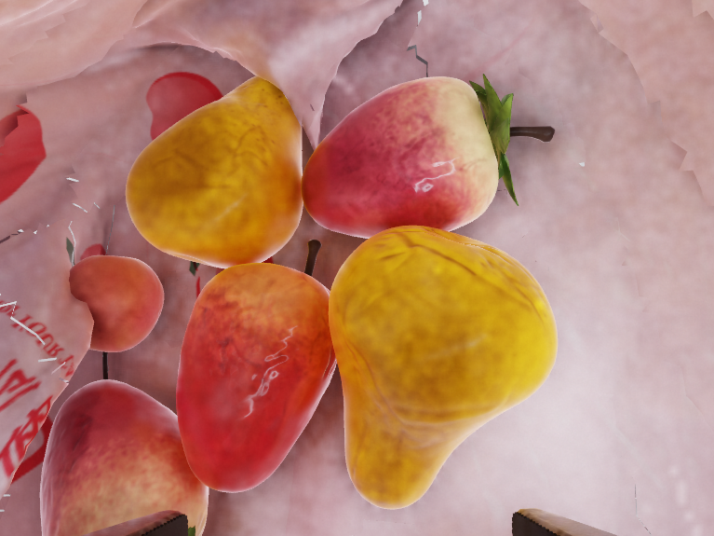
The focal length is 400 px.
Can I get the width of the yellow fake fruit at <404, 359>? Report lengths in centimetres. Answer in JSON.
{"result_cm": 6.5}

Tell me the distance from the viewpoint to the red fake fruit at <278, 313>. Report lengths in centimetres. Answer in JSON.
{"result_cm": 12.2}

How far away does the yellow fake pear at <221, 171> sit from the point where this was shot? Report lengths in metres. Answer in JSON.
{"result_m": 0.133}

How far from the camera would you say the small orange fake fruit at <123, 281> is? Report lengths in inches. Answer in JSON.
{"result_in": 6.1}

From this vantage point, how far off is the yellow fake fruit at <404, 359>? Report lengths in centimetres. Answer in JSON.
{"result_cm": 9.2}

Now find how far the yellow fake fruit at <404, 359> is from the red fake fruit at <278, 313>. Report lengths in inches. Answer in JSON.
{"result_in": 1.8}

